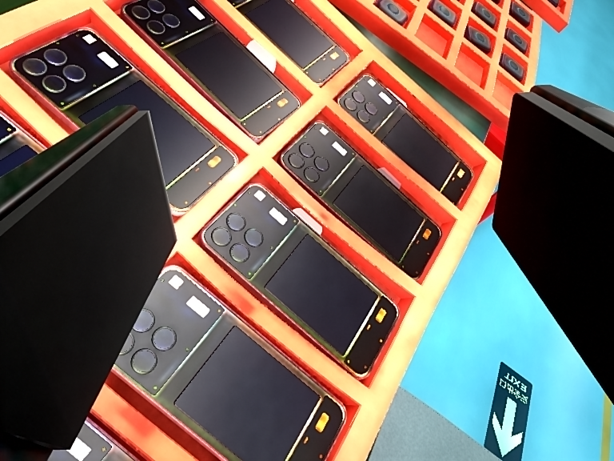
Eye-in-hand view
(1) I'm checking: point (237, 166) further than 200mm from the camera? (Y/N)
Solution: Y
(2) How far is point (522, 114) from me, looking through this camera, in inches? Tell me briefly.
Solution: Along the camera's viewing axis, point (522, 114) is 3.2in out.
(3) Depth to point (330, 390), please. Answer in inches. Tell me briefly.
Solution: The z-distance from the camera to point (330, 390) is 13.1in.
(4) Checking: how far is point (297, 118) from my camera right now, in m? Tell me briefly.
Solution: Seen from the camera, point (297, 118) lies at a depth of 0.424m.
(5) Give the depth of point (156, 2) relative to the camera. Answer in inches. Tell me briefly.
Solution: Point (156, 2) sits 16.2in from the camera.
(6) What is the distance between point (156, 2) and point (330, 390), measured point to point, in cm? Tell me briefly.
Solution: Straight-line distance, point (156, 2) to point (330, 390): 36.1cm.
